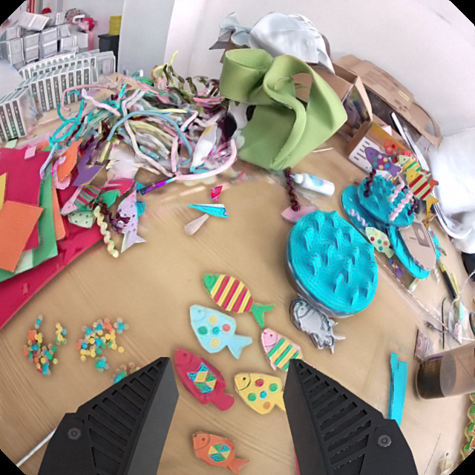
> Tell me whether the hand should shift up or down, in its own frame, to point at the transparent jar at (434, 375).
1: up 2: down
2
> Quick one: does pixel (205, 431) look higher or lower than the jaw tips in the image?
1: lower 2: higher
1
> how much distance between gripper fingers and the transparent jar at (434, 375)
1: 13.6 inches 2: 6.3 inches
1
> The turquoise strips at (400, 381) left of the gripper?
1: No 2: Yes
1
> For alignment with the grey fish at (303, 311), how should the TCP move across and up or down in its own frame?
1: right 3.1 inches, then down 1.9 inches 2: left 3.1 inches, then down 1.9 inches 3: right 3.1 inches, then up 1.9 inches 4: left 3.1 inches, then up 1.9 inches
1
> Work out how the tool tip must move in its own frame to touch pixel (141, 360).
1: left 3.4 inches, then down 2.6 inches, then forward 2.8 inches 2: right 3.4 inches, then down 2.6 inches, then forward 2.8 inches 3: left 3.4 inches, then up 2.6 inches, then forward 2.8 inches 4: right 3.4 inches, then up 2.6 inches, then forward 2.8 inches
1
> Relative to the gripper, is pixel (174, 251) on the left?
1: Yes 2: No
1
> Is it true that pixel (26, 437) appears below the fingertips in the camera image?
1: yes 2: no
1
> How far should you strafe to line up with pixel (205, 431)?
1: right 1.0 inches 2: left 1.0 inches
2
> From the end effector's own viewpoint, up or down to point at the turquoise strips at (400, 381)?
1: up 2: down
2
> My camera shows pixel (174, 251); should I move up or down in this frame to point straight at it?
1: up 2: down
1
